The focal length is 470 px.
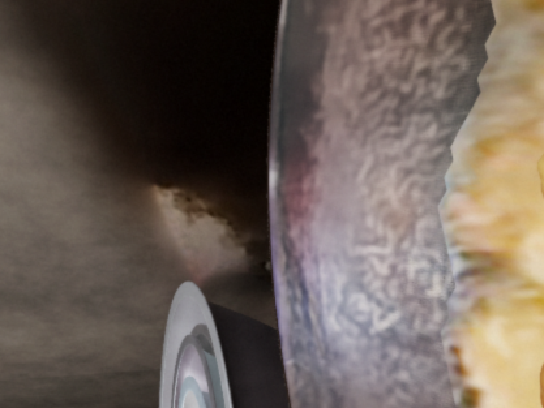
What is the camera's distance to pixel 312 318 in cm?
34.6

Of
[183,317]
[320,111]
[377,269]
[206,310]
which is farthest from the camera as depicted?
[183,317]

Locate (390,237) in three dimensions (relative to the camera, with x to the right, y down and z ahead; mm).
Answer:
(81, 24, 333)

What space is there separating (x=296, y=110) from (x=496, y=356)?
216mm

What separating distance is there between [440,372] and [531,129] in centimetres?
15.1

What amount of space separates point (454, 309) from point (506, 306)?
0.096ft

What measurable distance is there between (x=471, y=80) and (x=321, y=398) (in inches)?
9.00

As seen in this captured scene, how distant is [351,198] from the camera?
0.35 m

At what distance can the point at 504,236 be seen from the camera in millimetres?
286

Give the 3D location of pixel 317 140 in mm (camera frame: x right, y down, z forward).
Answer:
(34, -48, 365)

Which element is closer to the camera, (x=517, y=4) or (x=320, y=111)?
(x=517, y=4)

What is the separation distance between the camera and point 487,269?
0.950ft

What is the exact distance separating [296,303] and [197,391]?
0.29 metres

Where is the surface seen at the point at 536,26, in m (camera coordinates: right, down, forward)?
(0.143, -0.096, 0.277)

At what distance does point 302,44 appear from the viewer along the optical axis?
0.36 meters

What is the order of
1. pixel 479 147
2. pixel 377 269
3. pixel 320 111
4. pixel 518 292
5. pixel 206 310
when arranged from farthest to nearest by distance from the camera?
pixel 206 310 → pixel 320 111 → pixel 377 269 → pixel 479 147 → pixel 518 292

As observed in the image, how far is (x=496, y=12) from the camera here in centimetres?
29.0

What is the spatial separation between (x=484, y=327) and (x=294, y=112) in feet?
0.66

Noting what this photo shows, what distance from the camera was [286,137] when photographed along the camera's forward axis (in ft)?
1.24

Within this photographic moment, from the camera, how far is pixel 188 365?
76.6cm

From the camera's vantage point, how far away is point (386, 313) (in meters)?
0.32

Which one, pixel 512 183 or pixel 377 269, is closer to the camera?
pixel 512 183

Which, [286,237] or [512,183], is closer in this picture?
[512,183]
